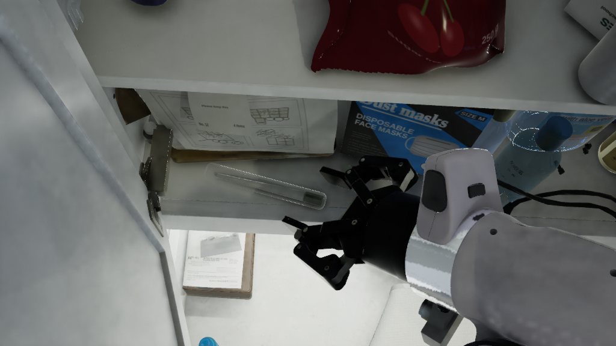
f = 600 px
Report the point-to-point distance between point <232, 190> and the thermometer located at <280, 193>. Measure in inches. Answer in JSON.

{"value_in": 2.2}

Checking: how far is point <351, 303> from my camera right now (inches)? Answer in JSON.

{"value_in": 46.1}

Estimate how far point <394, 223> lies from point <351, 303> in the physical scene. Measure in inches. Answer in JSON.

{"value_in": 27.6}

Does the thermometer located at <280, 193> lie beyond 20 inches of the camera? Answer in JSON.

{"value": true}

